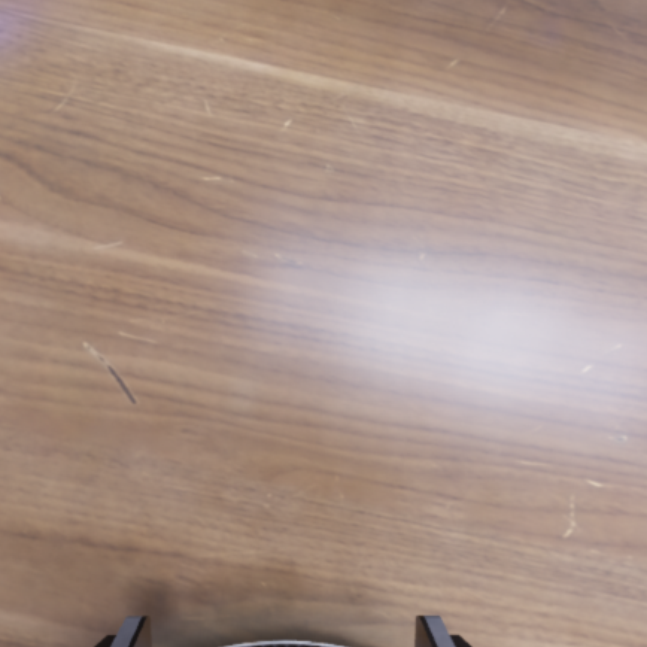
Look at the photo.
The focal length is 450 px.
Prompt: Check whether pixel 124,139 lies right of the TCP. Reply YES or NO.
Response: NO

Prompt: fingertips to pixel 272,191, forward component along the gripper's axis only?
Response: About 84mm

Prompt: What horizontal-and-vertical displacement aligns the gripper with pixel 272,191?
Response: Left by 6mm, up by 163mm

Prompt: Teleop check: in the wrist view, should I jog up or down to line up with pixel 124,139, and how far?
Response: Up by 189mm

